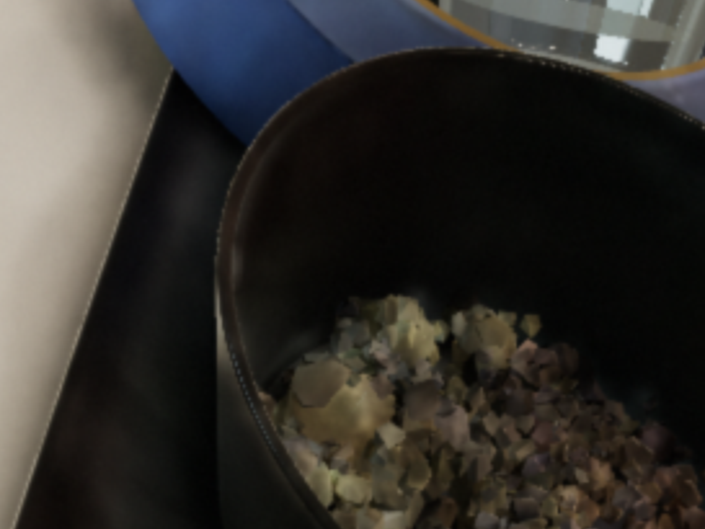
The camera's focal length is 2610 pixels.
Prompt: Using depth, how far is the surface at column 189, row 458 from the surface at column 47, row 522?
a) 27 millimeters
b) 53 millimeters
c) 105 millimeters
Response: a)

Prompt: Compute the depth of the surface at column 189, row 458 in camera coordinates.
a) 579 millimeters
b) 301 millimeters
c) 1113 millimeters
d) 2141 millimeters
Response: b)

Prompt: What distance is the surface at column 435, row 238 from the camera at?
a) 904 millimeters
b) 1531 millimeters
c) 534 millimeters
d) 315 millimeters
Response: d)

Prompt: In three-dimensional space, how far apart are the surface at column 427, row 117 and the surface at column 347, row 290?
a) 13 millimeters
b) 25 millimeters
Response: b)

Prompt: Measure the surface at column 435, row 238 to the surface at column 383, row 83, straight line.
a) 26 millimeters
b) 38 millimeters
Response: a)

